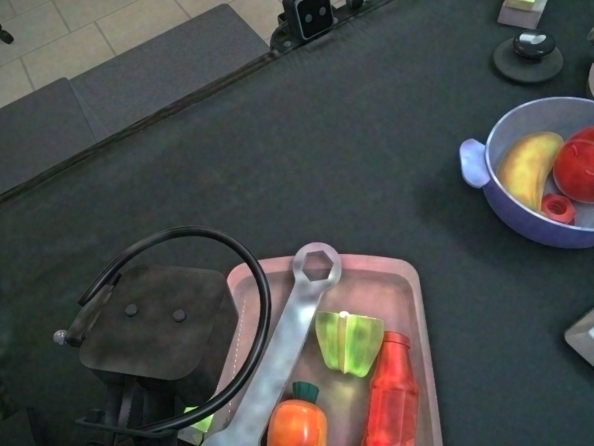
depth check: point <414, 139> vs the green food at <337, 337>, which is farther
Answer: Point <414, 139> sits farther back.
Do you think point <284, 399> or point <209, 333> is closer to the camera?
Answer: I'd say point <209, 333>.
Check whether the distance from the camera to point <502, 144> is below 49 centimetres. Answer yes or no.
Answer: Yes
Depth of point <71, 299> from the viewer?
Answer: Roughly 36.0 centimetres.
